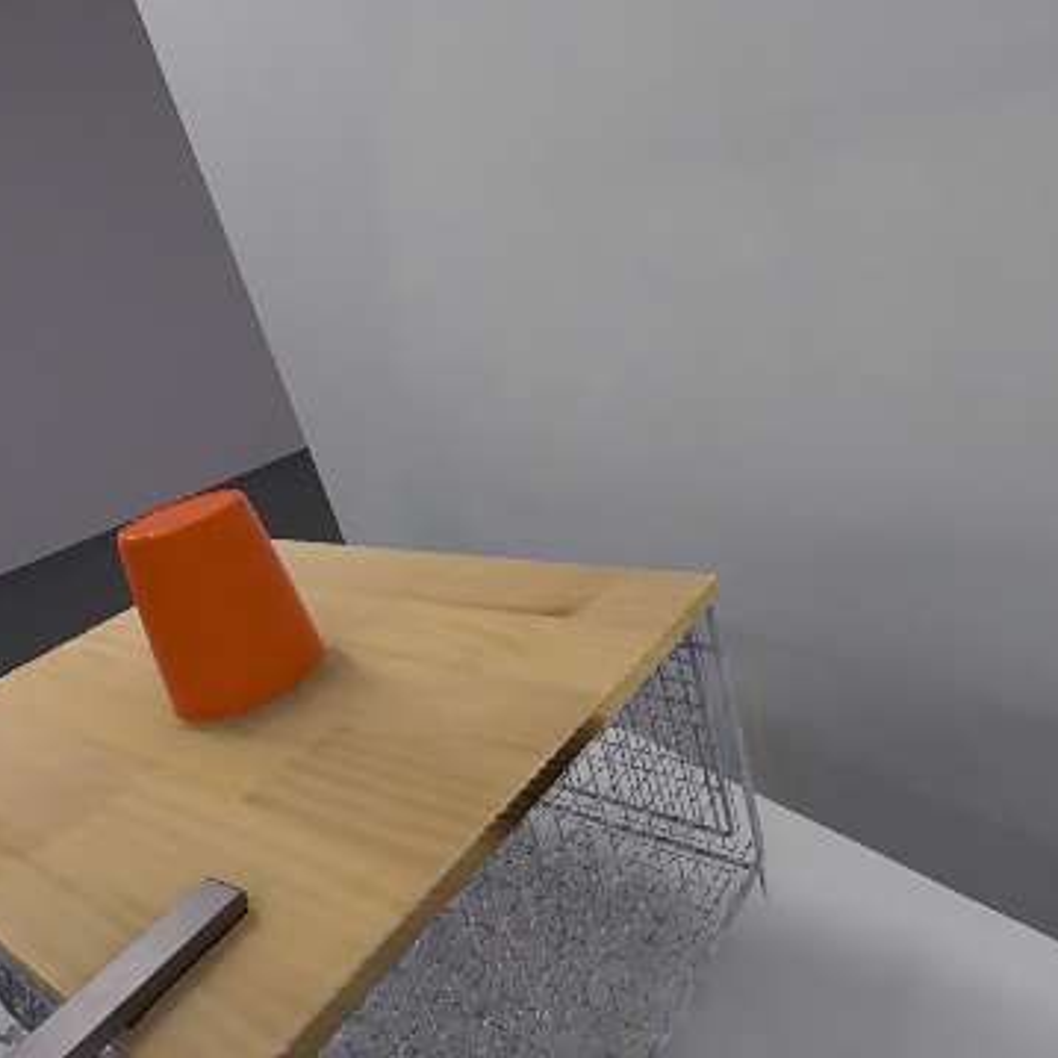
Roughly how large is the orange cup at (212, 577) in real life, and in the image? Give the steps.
Real span ~ 9.9 cm
Endpoints: (184, 498), (259, 707)
Apparent span = sqrt((259 - 184)**2 + (707 - 498)**2) = 222 px
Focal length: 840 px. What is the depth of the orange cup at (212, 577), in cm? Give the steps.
Distance from the camera = focal length * real span / apparent span = 840 * 9.9 / 222 = 37.5 cm
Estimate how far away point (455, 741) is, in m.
0.308
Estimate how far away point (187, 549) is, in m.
0.341
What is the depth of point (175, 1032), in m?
0.217
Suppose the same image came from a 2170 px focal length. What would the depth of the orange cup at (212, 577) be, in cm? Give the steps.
Distance from the camera = focal length * real span / apparent span = 2170 * 9.9 / 222 = 96.8 cm
